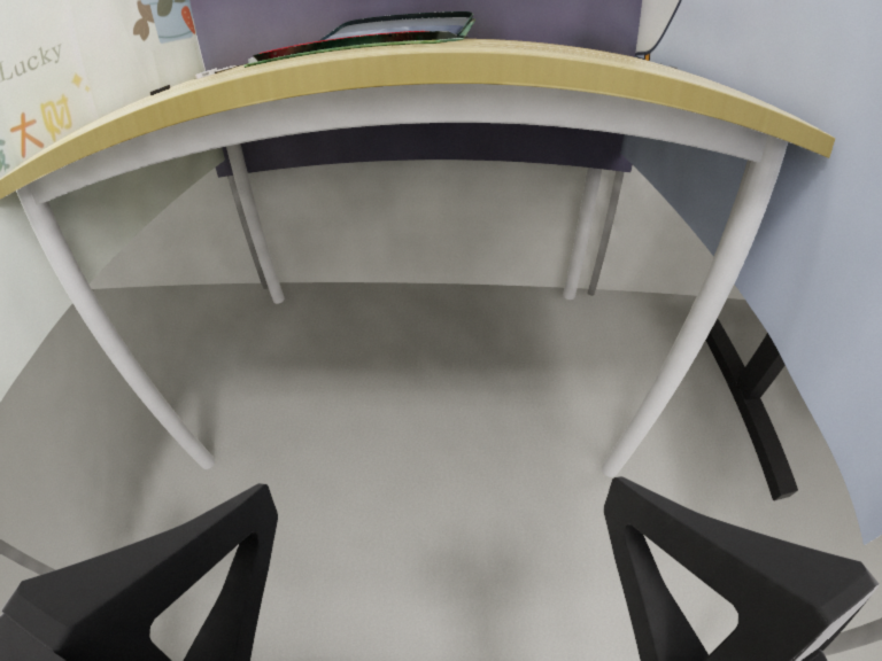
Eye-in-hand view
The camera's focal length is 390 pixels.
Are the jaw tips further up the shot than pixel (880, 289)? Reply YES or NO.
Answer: NO
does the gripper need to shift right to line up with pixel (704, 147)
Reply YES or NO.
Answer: YES
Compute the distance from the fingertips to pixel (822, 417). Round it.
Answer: approx. 43 cm
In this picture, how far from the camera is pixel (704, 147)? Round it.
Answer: approx. 29 cm
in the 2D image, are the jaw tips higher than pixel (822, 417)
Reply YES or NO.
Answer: NO
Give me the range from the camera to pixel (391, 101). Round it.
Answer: approx. 28 cm
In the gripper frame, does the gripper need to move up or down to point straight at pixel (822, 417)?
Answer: down
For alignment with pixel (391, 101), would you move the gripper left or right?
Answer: left
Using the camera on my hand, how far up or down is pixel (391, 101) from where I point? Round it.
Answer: 16 cm up
